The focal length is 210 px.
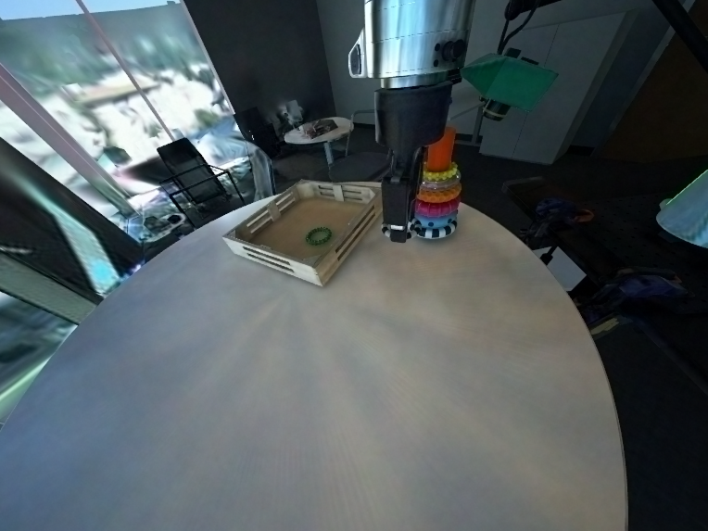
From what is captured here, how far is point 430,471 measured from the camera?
213mm

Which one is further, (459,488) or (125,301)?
(125,301)

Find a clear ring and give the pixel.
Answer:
(441, 182)

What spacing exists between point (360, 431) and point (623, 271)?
19.07 inches

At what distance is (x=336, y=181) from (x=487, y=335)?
1474 millimetres

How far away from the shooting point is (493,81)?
0.151m

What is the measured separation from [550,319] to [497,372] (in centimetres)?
12.0

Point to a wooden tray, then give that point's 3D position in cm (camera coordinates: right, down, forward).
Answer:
(268, 242), at (-21.8, -5.8, 53.4)

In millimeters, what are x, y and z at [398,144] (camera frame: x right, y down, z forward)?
(45, -124, 217)

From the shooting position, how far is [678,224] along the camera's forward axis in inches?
15.02

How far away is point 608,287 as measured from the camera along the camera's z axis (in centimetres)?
37.4

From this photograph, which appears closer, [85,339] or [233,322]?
[233,322]

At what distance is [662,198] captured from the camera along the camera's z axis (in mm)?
493

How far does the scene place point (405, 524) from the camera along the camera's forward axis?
19.2cm

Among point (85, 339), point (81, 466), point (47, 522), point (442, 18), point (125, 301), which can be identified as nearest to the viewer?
point (442, 18)

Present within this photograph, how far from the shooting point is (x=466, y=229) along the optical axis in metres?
0.459

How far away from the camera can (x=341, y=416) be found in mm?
256

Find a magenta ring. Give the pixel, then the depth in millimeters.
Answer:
(430, 207), 403 millimeters

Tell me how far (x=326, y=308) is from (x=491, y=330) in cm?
25.5

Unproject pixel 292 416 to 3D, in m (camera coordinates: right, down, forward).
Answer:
(-0.078, 0.191, 0.264)
